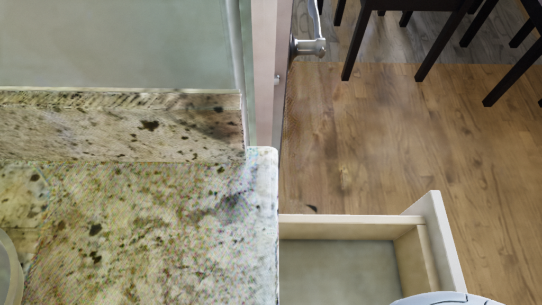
Guess how far the spot at [19, 14] is from the lens. Answer in centimetres. Format: JSON

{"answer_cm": 21.4}

Guess how far the spot at [458, 104] is from the lens. Answer in centimetres. Format: JSON

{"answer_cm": 157.5}

Guess how far the spot at [182, 0] is from the lens. Answer in centimetres. Format: JSON

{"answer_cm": 20.4}

Guess how far the spot at [146, 65] is from the lens. Answer in centimetres. Format: JSON

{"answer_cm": 25.6}

Guess how far the spot at [208, 225] is from the lens. Answer in centimetres. Format: JSON

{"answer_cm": 32.7}

Guess how far the spot at [498, 143] is from the lens. Answer in centimetres. Format: JSON

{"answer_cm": 147.0}

Depth of the spot at [351, 213] from the viewer in centimetres? Format: JSON

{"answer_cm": 129.5}

Tell me how far it is between the spot at [458, 104] and the spot at [146, 65]. Answer in centimetres. Format: JSON

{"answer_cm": 168.0}

